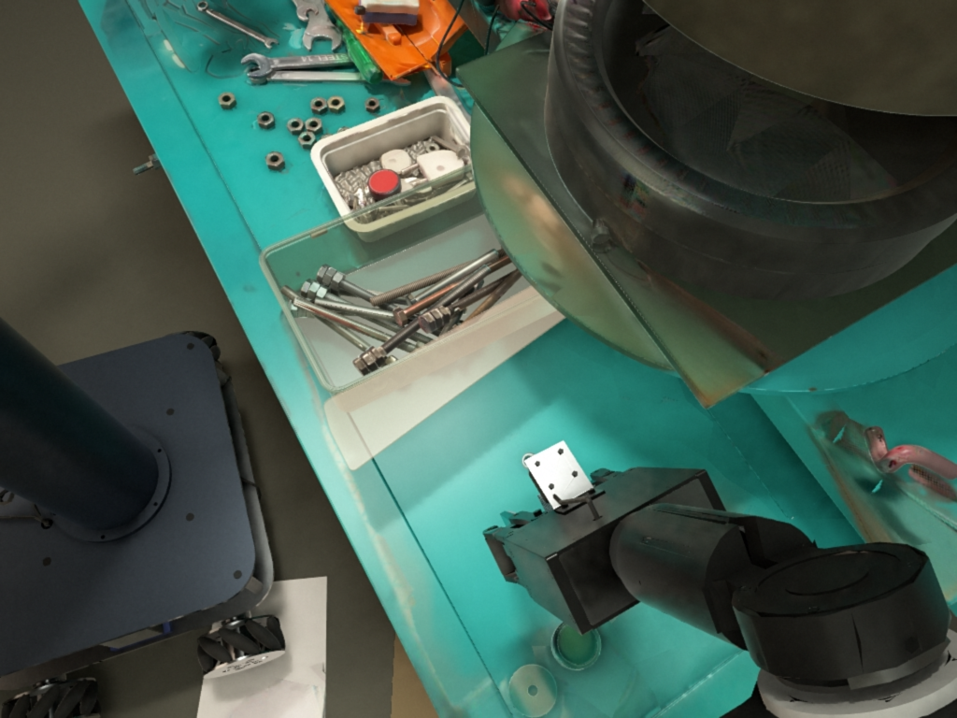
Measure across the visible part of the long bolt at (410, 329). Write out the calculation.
Actual span ≈ 15.2 cm
Opposite edges: (357, 370), (490, 270)
Span in pixels = √((490 - 357)² + (370 - 270)²) = 166 px
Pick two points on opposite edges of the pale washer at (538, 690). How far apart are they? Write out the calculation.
Actual span ≈ 3.7 cm
Opposite edges: (508, 690), (556, 690)
Span in pixels = 556 - 508 = 48 px
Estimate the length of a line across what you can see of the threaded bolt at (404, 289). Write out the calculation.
Actual span ≈ 8.9 cm
Opposite edges: (370, 302), (457, 270)
Span in pixels = √((457 - 370)² + (302 - 270)²) = 93 px
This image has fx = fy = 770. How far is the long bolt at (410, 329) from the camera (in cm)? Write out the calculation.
Distance from the camera = focal length · actual span / span in pixels = 770 · 15.2 / 166 = 70.5 cm
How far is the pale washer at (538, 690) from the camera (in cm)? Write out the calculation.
Distance from the camera = focal length · actual span / span in pixels = 770 · 3.7 / 48 = 59.4 cm
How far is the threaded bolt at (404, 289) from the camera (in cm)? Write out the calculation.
Distance from the camera = focal length · actual span / span in pixels = 770 · 8.9 / 93 = 73.7 cm
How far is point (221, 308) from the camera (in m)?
1.69
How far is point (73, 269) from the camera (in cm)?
171.8
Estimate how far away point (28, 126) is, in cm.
188.2
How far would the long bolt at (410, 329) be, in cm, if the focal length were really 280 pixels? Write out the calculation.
Distance from the camera = focal length · actual span / span in pixels = 280 · 15.2 / 166 = 25.6 cm
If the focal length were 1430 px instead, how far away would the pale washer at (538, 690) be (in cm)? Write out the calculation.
Distance from the camera = focal length · actual span / span in pixels = 1430 · 3.7 / 48 = 110.2 cm
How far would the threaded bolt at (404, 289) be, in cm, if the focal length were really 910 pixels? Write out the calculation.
Distance from the camera = focal length · actual span / span in pixels = 910 · 8.9 / 93 = 87.1 cm
